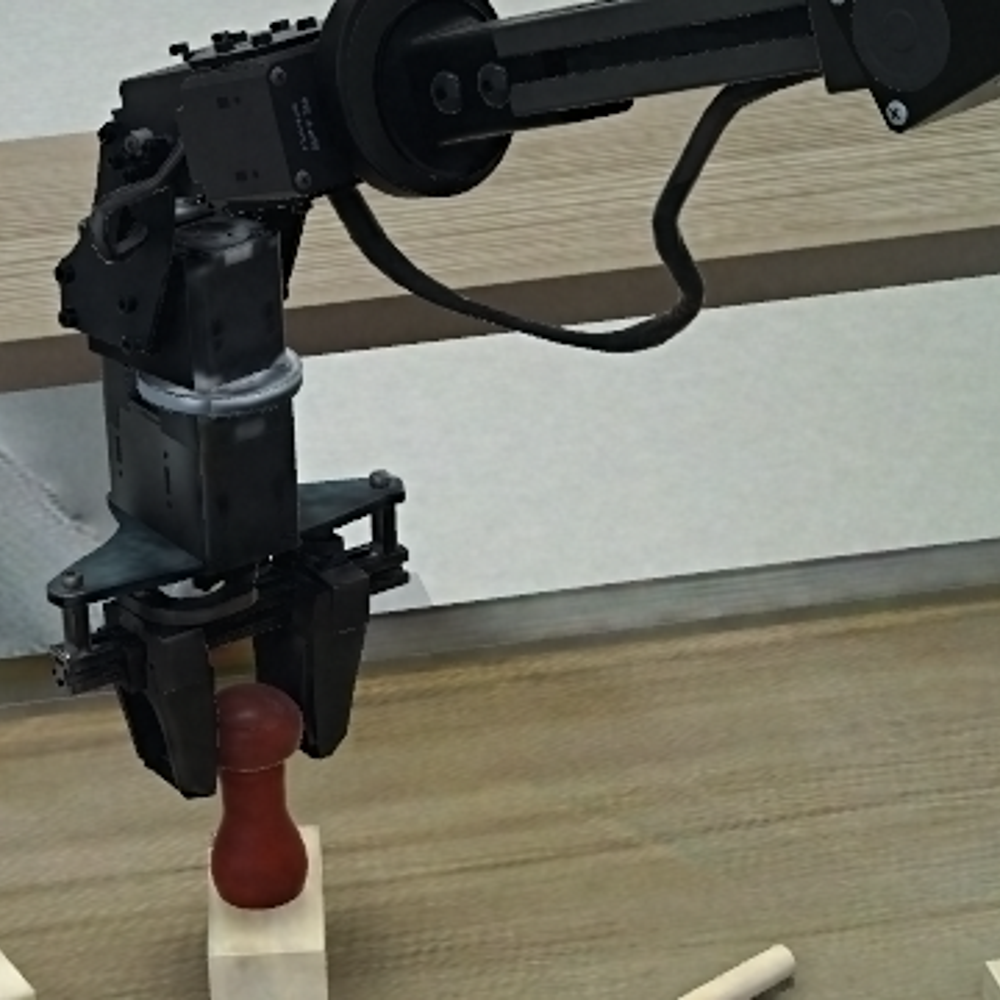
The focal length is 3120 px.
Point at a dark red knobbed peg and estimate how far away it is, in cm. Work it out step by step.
Location: (273, 854)
Edge pixels: (259, 683), (259, 910)
Apparent size = 910 - 683 = 227 px
True size ≈ 6.0 cm
Depth = focal length * true size / apparent size = 3120 * 6.0 / 227 = 82.5 cm
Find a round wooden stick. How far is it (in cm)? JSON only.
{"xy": [748, 987], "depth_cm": 79.6}
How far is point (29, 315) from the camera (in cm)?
90.3
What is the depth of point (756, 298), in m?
0.92
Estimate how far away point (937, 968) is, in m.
0.81
